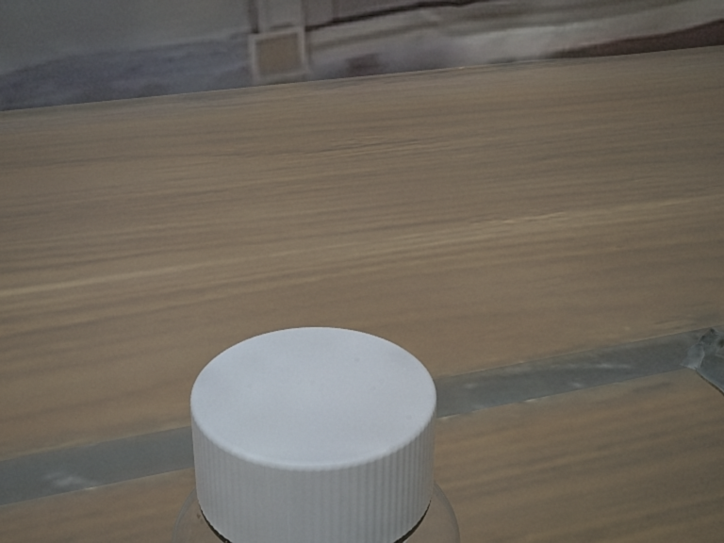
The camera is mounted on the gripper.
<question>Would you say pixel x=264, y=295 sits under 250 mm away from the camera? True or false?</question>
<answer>false</answer>
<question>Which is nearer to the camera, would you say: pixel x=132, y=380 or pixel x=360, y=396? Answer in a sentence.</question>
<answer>Looking at pixel x=132, y=380 and pixel x=360, y=396, what sits nearer the lens is pixel x=360, y=396.</answer>
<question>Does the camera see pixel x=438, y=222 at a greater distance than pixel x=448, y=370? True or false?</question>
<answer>true</answer>
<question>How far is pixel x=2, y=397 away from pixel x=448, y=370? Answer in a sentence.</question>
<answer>Taking depth into account, pixel x=2, y=397 and pixel x=448, y=370 are 125 mm apart.</answer>
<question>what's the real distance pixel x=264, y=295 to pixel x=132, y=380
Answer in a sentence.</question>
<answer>The segment joining pixel x=264, y=295 and pixel x=132, y=380 has a length of 60 mm.</answer>
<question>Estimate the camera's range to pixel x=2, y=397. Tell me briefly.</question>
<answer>The picture puts pixel x=2, y=397 at a depth of 296 mm.</answer>
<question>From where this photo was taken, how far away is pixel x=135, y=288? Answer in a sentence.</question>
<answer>From where the picture was taken, pixel x=135, y=288 is about 351 mm away.</answer>
